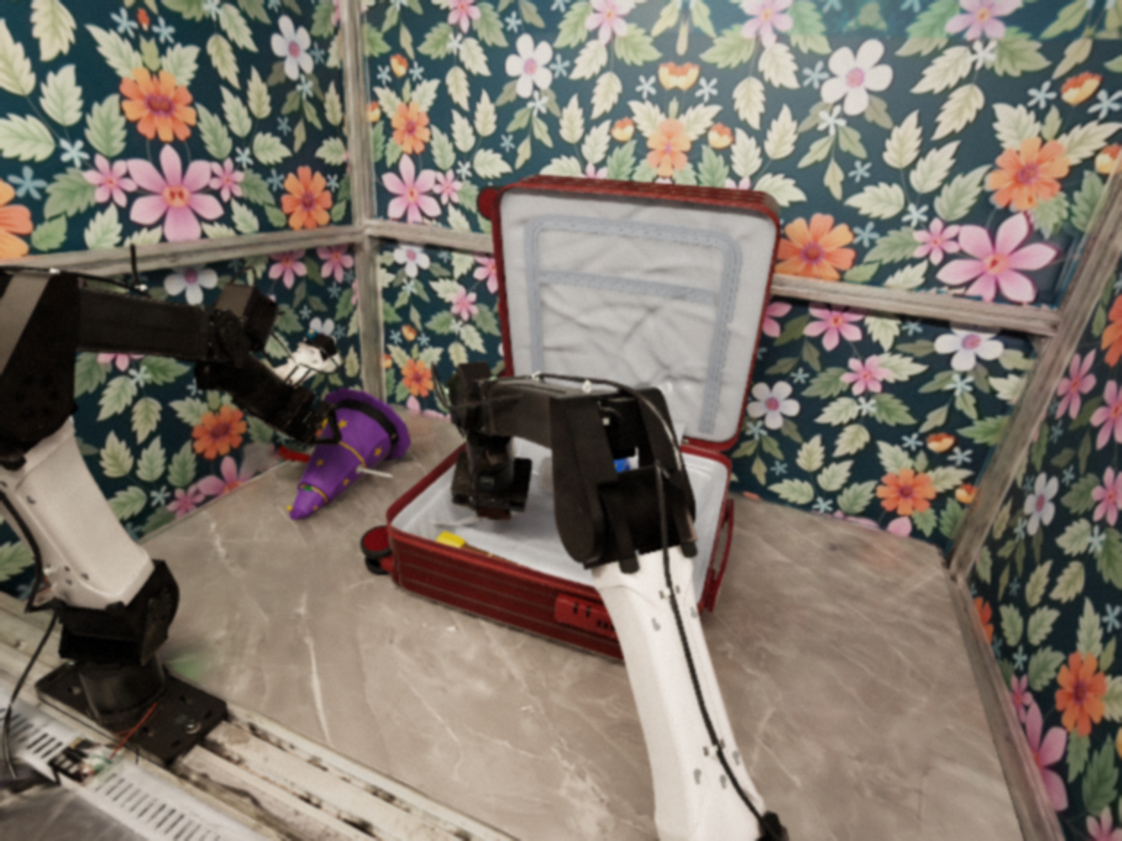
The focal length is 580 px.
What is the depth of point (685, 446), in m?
0.986
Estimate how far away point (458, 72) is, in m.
1.026
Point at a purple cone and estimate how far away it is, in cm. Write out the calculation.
Pixel: (374, 416)
Edges: (355, 389), (384, 459)
Apparent size = √((384 − 355)² + (459 − 389)²) = 76 px
Real size ≈ 13.7 cm
Distance = focal length × real size ÷ apparent size = 580 × 13.7 ÷ 76 = 104.6 cm
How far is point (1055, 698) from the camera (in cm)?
67.7
